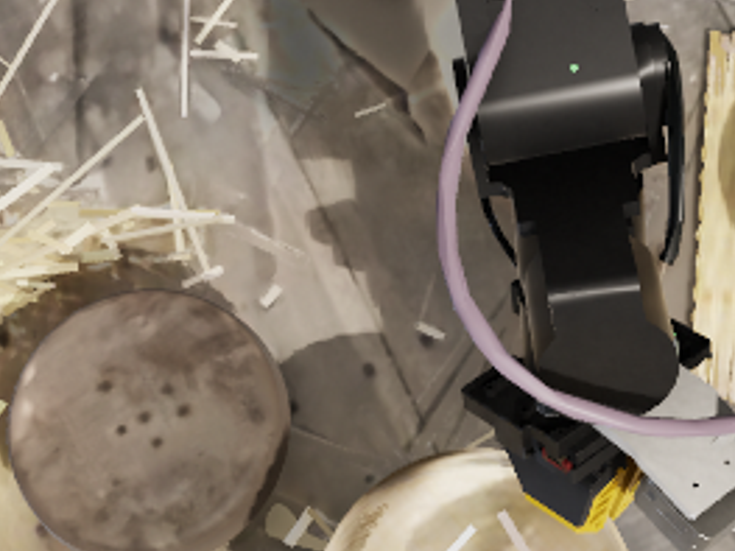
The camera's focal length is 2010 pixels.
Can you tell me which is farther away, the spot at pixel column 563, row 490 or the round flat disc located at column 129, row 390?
the round flat disc located at column 129, row 390
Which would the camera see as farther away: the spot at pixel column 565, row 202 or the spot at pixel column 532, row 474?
the spot at pixel column 532, row 474
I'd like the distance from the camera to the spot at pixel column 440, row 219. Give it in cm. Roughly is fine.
about 78 cm
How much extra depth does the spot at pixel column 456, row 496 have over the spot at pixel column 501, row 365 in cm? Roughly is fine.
about 24 cm
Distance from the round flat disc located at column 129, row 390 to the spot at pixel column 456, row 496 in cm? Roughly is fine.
about 21 cm
